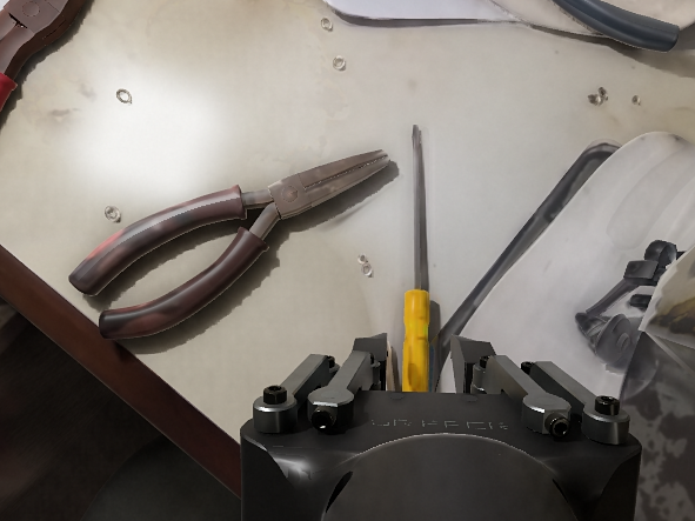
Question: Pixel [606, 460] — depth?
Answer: 10.5 cm.

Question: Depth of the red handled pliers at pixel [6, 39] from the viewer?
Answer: Roughly 26.7 cm from the viewpoint.

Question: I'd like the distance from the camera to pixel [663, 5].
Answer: It's roughly 28.4 cm from the lens.

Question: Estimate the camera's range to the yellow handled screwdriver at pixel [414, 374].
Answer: Roughly 24.4 cm.

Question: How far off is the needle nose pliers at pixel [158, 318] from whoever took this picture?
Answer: It's about 24.4 cm away.

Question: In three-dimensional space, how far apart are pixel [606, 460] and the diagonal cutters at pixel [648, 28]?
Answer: ~25.6 cm

